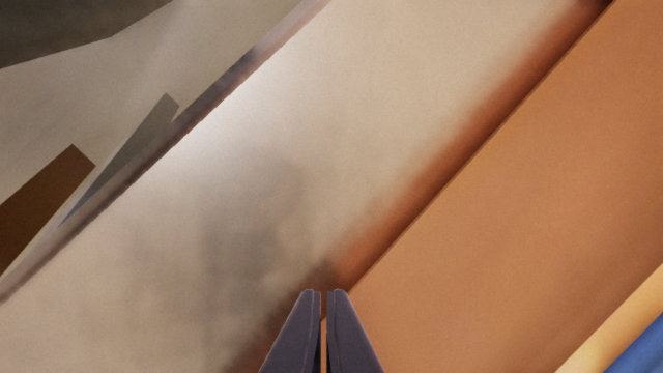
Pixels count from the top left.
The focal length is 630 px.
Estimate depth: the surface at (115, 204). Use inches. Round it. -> 5
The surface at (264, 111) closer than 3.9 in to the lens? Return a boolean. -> false
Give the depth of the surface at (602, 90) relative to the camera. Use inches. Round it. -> 5
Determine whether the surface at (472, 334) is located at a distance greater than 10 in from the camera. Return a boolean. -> false
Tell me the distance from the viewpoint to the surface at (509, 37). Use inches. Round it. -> 5
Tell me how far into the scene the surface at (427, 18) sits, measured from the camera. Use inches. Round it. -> 5
